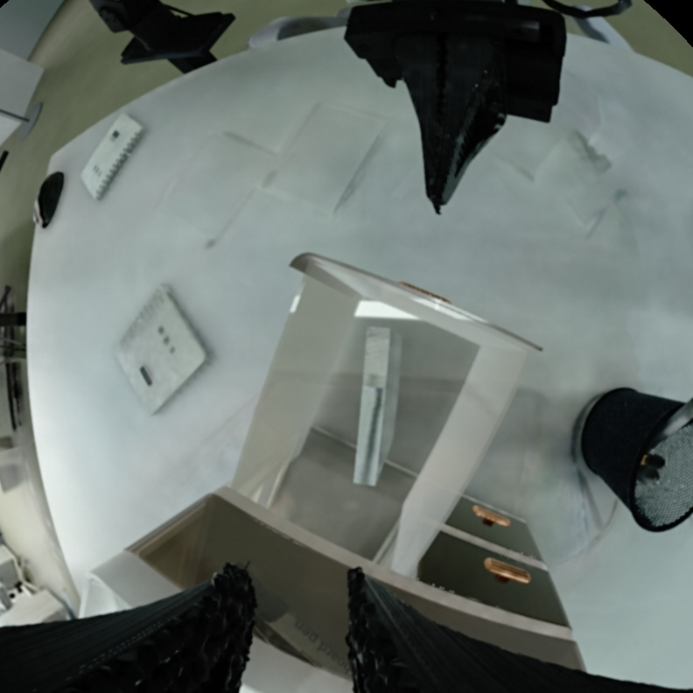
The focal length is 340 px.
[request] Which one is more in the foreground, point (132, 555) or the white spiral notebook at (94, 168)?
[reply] point (132, 555)
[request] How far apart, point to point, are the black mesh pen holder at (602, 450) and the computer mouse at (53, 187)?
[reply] roughly 73.2 cm
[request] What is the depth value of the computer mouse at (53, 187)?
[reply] roughly 35.1 cm
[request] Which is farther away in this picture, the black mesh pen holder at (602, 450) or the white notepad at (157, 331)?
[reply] the white notepad
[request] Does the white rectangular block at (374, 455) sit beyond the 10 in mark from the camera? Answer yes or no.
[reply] no
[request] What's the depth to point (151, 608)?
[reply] roughly 3.2 cm
